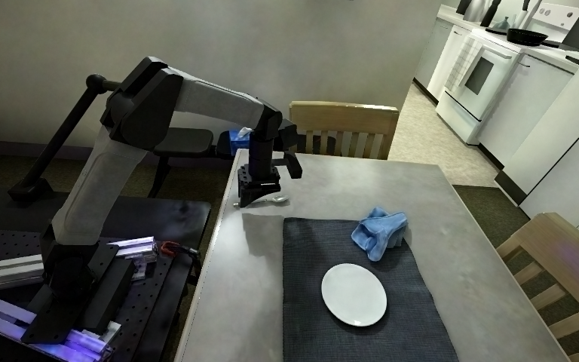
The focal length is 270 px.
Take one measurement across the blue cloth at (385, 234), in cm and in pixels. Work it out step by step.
Real size ≈ 11.0 cm
Edges: (369, 215), (395, 245)
Size in pixels = √((395 - 369)² + (245 - 215)²) = 40 px
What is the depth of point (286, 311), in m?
0.554
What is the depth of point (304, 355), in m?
0.495
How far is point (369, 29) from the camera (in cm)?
148.6
